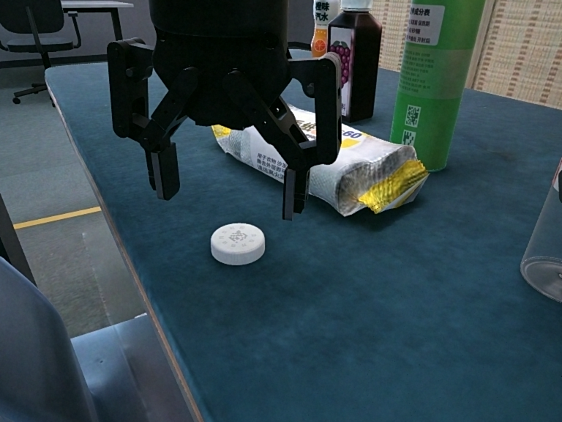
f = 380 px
Please estimate how far the spot at pixel 129,40 lies from the spot at pixel 306,158. Measure in mm. Number only.
129
What is the depth value of the spot at pixel 525,75? Measure in mm. Number only.
807
Next, the distance between the spot at pixel 255,55 and the spot at pixel 525,75. Measure in mm. Number only.
823
Find the depth of the spot at pixel 157,158. Measure in mm. Number only.
256
Distance from the spot at pixel 283,156 to the spot at pixel 413,74? Measure in mm. Number only.
219
